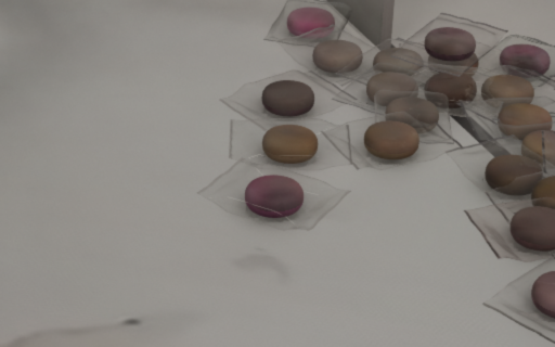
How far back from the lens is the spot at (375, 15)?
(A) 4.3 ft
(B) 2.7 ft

(A)

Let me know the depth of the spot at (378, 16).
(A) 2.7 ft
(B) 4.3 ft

(B)

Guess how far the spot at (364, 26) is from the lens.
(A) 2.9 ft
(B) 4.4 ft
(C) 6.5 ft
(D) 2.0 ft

(B)

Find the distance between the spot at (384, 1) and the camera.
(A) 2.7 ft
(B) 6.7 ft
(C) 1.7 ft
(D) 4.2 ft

(D)

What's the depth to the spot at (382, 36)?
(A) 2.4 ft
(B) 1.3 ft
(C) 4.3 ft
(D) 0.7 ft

(C)

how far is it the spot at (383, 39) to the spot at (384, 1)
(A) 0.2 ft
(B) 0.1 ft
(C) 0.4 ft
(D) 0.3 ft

(B)

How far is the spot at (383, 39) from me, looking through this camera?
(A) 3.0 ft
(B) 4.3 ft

(B)

